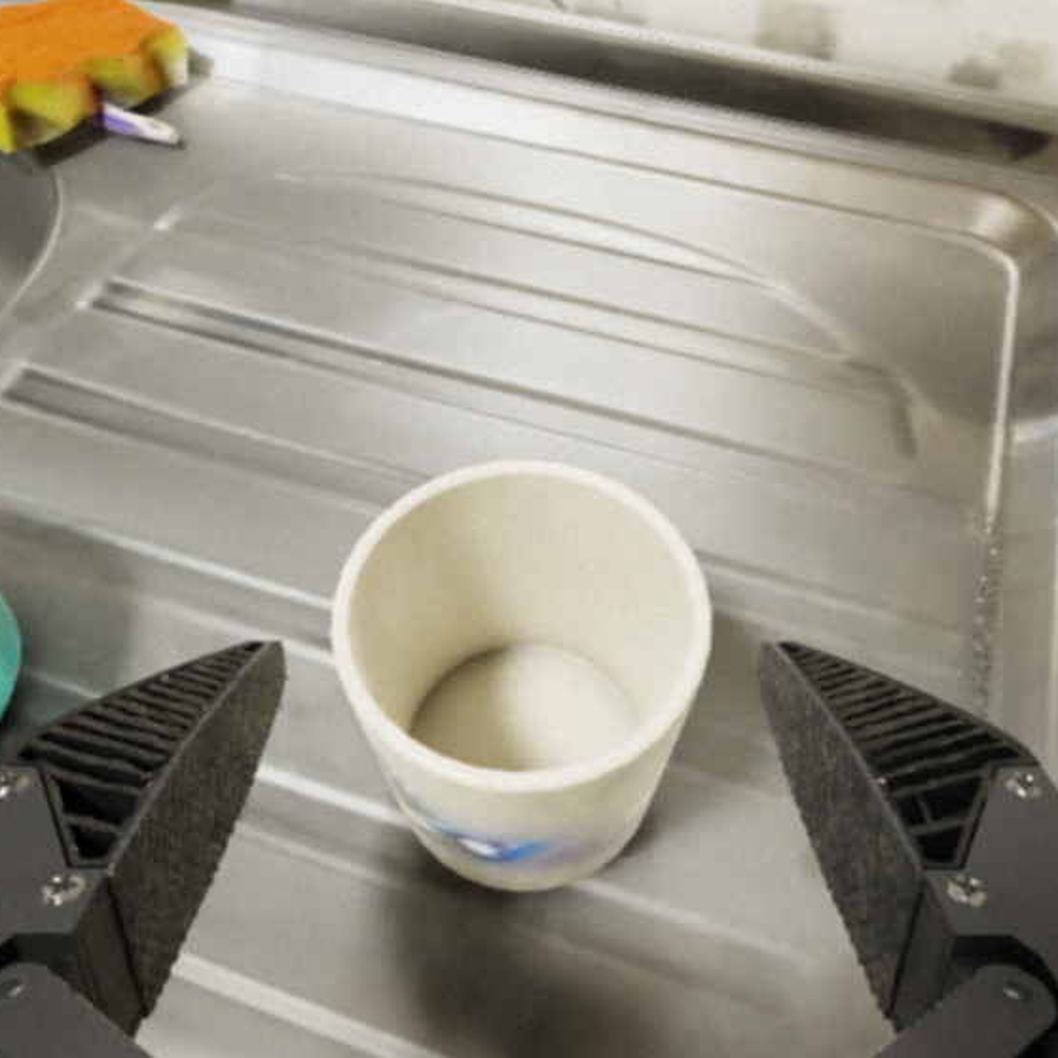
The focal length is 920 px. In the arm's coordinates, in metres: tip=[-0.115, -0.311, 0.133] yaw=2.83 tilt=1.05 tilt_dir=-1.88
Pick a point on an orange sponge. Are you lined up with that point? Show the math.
Orange sponge: at (99, 54)
Going straight down, the gripper lands at: (525, 735)
Offset right in the image: about -0.194 m
Offset up in the image: about 0.317 m
Image right, in the arm's axes = (cos(yaw), sin(yaw)) = (cos(2.83), sin(2.83)) = (-0.952, 0.307)
Image up, in the arm's axes = (-sin(yaw), cos(yaw)) = (-0.307, -0.952)
Move = offset right * image right + offset up * image up = -0.194 * (-0.952, 0.307) + 0.317 * (-0.307, -0.952) = (0.087, -0.361) m
Target = tip + move = (-0.115, -0.311) + (0.087, -0.361) = (-0.028, -0.672) m
Distance to move = sqrt(0.087^2 + (-0.361)^2) = 0.371 m
Lined up (within 0.02 m)? 0.371 >= 0.02, so no
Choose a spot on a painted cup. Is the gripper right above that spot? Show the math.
Painted cup: at (522, 647)
Going straight down, the gripper lands at: (525, 735)
Offset right in the image: about -0.001 m
Offset up in the image: about 0.027 m
Image right, in the arm's axes = (cos(yaw), sin(yaw)) = (cos(2.83), sin(2.83)) = (-0.952, 0.307)
Image up, in the arm's axes = (-sin(yaw), cos(yaw)) = (-0.307, -0.952)
Move = offset right * image right + offset up * image up = -0.001 * (-0.952, 0.307) + 0.027 * (-0.307, -0.952) = (-0.007, -0.026) m
Target = tip + move = (-0.115, -0.311) + (-0.007, -0.026) = (-0.122, -0.337) m
Distance to move = sqrt((-0.007)^2 + (-0.026)^2) = 0.027 m
Lined up (within 0.02 m)? 0.027 >= 0.02, so no
